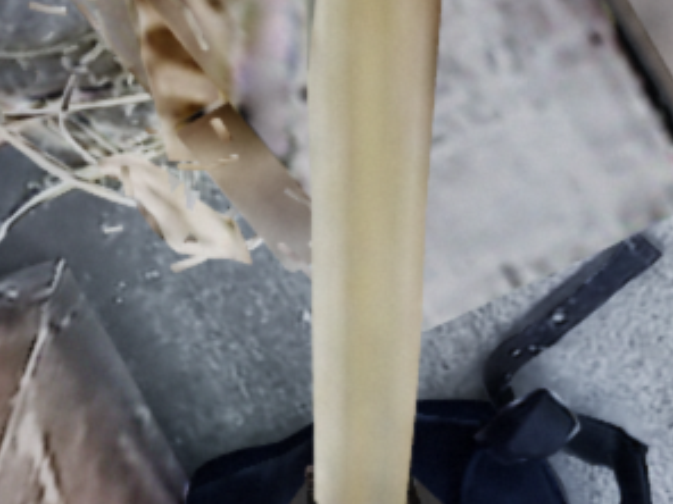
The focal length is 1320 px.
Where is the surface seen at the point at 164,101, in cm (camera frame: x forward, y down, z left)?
(22.3, -2.6, 2.9)

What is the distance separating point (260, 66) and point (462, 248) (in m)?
0.043

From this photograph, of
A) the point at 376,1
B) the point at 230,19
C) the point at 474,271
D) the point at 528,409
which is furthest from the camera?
the point at 528,409

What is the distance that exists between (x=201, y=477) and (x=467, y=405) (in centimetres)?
18.6

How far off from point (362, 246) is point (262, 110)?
103mm

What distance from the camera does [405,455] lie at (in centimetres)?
9.4

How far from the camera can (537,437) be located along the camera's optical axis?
0.776m

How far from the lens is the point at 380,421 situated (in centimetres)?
9.3

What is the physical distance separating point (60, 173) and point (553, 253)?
534 mm

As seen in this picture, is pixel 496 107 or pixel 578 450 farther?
pixel 578 450

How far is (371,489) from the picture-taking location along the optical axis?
9.6 centimetres

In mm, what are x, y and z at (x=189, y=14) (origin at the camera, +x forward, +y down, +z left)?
(175, -32, 20)

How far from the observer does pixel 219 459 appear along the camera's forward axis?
0.887 meters

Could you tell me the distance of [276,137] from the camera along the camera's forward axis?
0.622 feet

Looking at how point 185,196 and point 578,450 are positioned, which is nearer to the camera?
point 185,196

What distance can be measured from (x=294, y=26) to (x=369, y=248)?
0.098 meters

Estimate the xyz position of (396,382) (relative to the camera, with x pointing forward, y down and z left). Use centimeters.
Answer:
(9.1, 0.9, -0.4)

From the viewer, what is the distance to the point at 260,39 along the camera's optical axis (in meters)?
0.180

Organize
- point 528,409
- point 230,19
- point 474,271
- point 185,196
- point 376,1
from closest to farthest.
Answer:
point 376,1 < point 230,19 < point 474,271 < point 185,196 < point 528,409

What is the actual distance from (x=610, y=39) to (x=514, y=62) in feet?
0.043

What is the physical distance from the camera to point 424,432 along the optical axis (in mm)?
824

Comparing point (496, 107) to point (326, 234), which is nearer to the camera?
point (326, 234)

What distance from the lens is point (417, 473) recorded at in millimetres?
790
